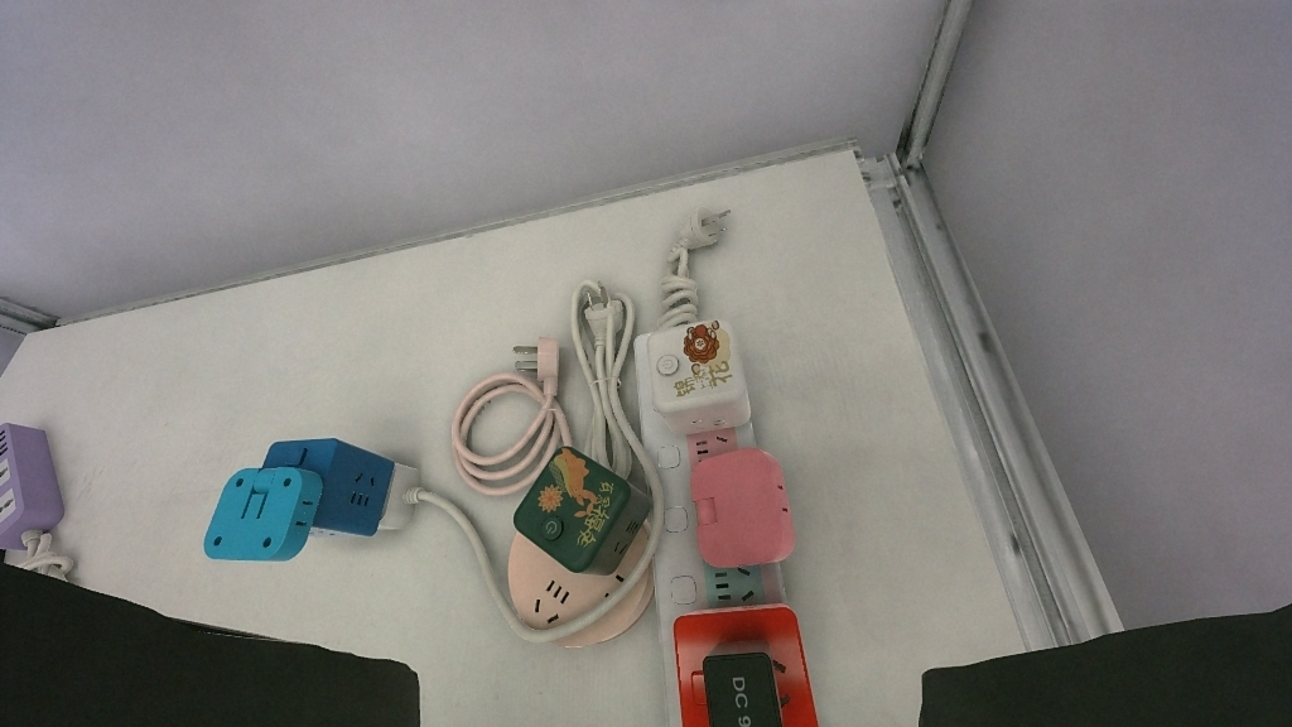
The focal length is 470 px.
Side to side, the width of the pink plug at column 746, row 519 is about 2.2 inches.
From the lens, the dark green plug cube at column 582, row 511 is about 10.5 inches away.
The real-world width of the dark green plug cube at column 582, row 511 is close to 2.9 inches.
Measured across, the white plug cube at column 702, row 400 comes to 2.2 inches.
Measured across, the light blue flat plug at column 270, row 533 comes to 2.6 inches.
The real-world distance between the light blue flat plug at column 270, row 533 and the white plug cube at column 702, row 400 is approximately 10.9 inches.
